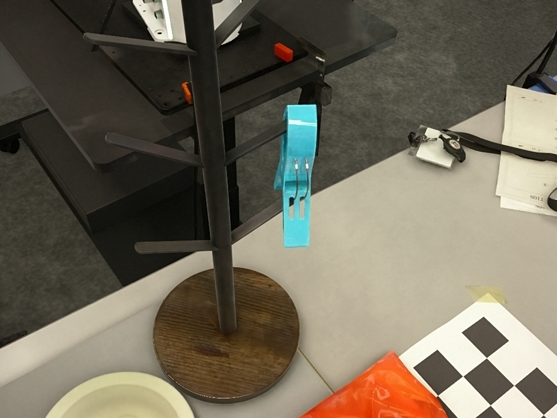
What is the distance between the camera and the blue peg at pixel (304, 126) (mm)? Format: JSON
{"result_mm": 411}
Taking depth into account, what's the distance between the black stand at pixel (211, 344) and pixel (236, 342) (mm)? Format: JSON
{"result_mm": 29}
Under 300 mm from the camera, the black stand at pixel (211, 344)? Format: JSON
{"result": false}
Estimate the distance that separates the black cord reel at pixel (451, 145) and the black strap at pixel (493, 147). Measure in mm. Format: JSON
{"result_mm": 80}
Which of these is closer to the viewer: pixel (326, 39) or the black strap at pixel (493, 147)? Format: JSON
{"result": "black strap at pixel (493, 147)"}
The black cord reel at pixel (451, 145) is how far from the camera (mm)? Format: JSON
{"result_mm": 849}
Which is nearer in depth, pixel (236, 210) or pixel (134, 353)? Format: JSON
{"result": "pixel (134, 353)"}
Estimate the depth separation of pixel (441, 181) relative to pixel (236, 342). Measure in mm. Format: JSON
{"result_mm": 212}
